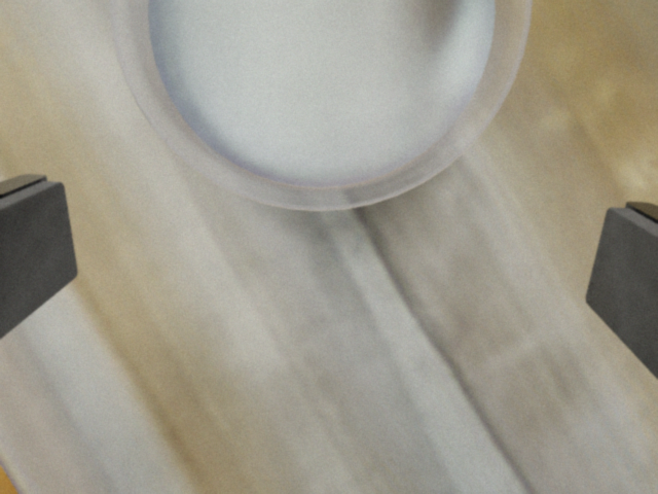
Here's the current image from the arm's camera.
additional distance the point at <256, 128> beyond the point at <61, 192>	3.3 cm.
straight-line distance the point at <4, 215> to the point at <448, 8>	9.8 cm.
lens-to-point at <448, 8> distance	11.4 cm.
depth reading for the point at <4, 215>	7.0 cm.
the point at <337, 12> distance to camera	11.5 cm.
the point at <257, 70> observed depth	11.6 cm.
